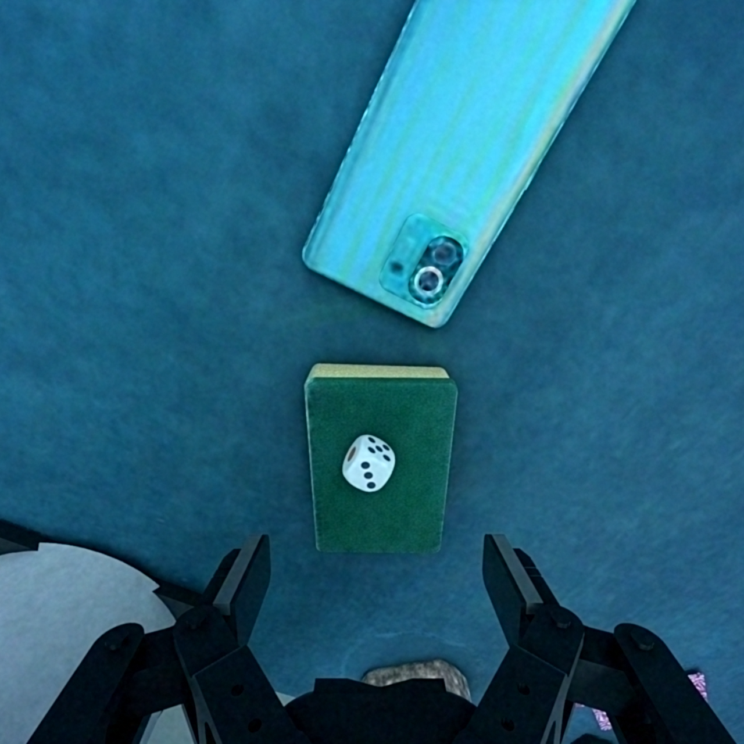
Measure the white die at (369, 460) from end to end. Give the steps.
True size ≈ 2.3 cm
Endpoints: (357, 487), (380, 440)
Size in the image = √((380 - 357)² + (487 - 440)²) = 52 px
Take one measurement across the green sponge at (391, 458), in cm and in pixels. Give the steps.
True size ≈ 6.6 cm
Endpoints: (309, 457), (449, 459)
Size in the image = √((449 - 309)² + (459 - 457)²) = 140 px
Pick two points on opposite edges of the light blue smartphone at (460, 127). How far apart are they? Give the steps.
True size ≈ 6.8 cm
Endpoints: (379, 80), (536, 171)
Size in the image = √((536 - 379)² + (171 - 80)²) = 181 px
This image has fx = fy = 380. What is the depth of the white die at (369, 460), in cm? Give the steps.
Distance from the camera = focal length · true size / size in the image = 380 · 2.3 / 52 = 16.8 cm
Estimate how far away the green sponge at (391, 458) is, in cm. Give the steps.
Distance from the camera = focal length · true size / size in the image = 380 · 6.6 / 140 = 17.9 cm
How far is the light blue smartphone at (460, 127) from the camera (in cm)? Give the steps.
Distance from the camera = focal length · true size / size in the image = 380 · 6.8 / 181 = 14.3 cm
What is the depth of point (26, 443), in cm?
20.9
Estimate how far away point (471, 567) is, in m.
0.247
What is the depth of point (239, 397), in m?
0.197
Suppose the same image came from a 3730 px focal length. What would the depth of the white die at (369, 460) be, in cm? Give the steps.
Distance from the camera = focal length · true size / size in the image = 3730 · 2.3 / 52 = 165.0 cm
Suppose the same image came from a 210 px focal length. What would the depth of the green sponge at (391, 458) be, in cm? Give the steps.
Distance from the camera = focal length · true size / size in the image = 210 · 6.6 / 140 = 9.9 cm
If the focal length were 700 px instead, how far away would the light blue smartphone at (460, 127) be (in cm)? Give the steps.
Distance from the camera = focal length · true size / size in the image = 700 · 6.8 / 181 = 26.3 cm
